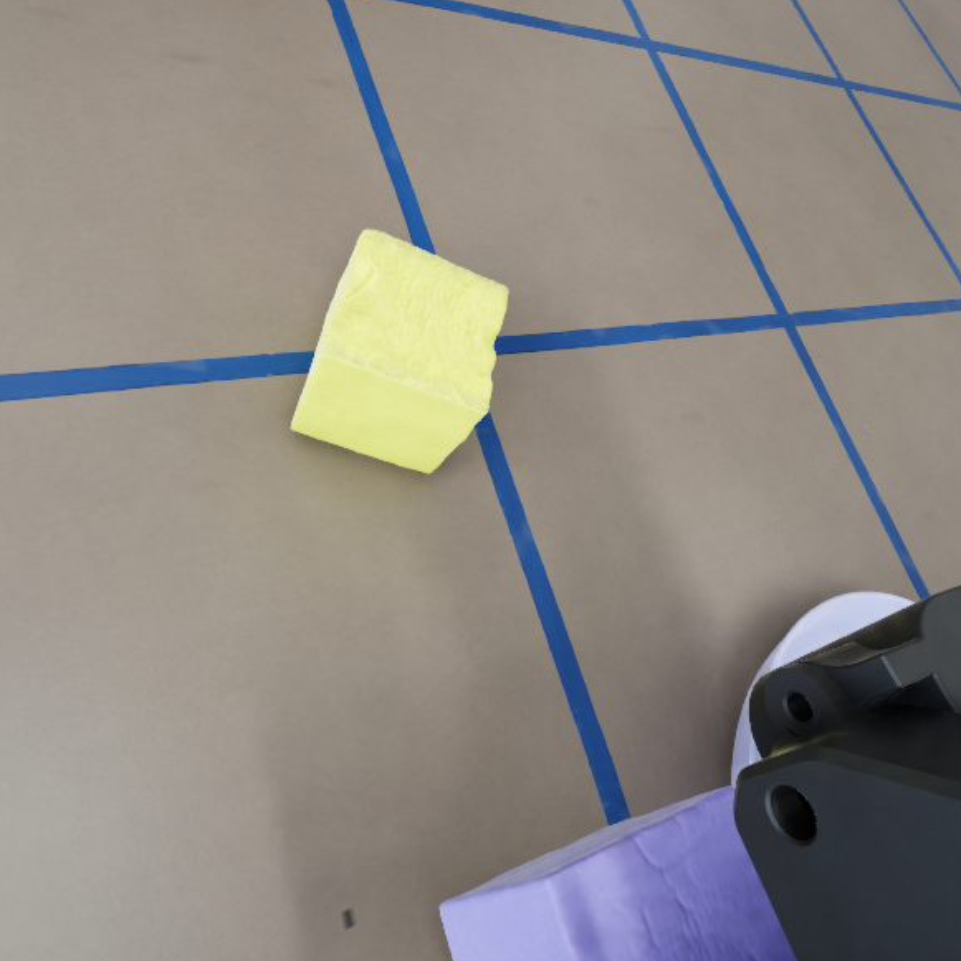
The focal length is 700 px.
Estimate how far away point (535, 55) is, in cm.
45.1
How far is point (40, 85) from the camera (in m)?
0.290
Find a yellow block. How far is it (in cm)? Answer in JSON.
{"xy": [414, 401], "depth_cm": 24.4}
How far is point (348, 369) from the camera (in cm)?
23.2
